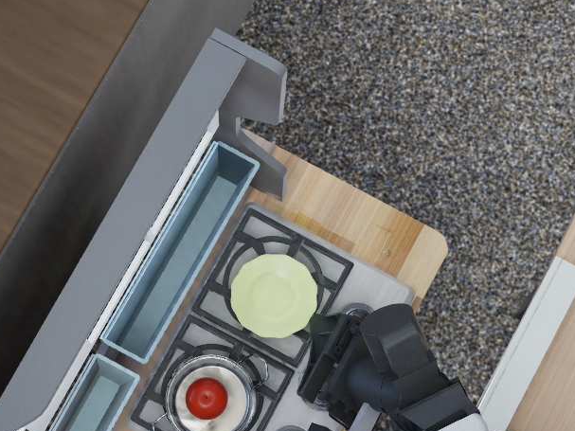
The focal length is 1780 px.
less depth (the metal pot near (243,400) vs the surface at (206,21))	The metal pot near (243,400)
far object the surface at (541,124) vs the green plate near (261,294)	The surface at (541,124)
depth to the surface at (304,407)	2.00 metres
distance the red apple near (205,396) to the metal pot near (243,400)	0.06 metres
